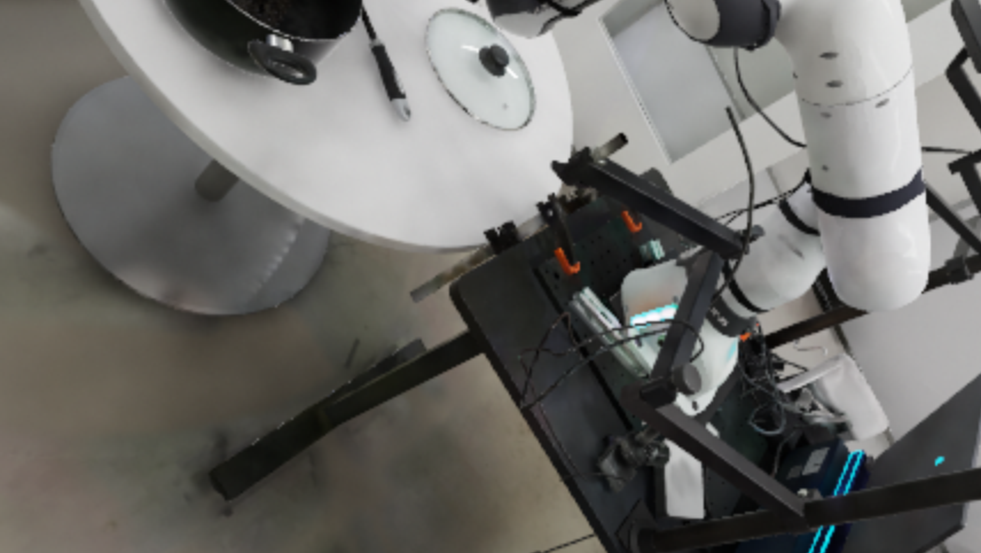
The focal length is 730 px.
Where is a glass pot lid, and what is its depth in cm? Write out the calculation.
Location: (473, 69)
Edge pixels: (429, 18), (531, 120)
Span in the image = sqrt((531 - 429)**2 + (120 - 18)**2) = 144 px
Physical span ~ 24.7 cm
Distance = focal length * physical span / span in the image = 730 * 24.7 / 144 = 125.2 cm
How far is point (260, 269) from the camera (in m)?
1.661
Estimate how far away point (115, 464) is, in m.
1.340
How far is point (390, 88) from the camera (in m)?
1.107
